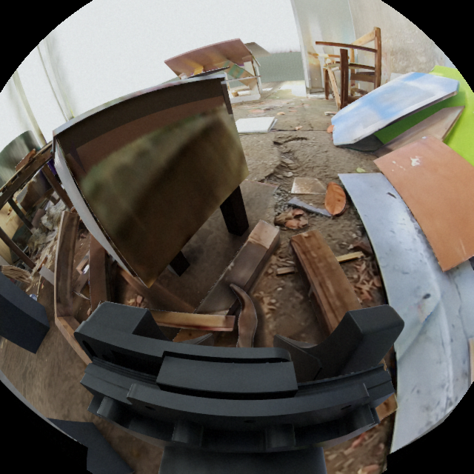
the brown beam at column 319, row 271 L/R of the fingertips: Right
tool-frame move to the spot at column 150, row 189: 11.6 centimetres to the left, then 11.1 centimetres up, then 11.2 centimetres forward
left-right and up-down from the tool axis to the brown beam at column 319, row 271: 12.7 centimetres to the right, then 2.6 centimetres down
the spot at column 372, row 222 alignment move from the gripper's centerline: 29.4 centimetres to the right, then 3.5 centimetres up
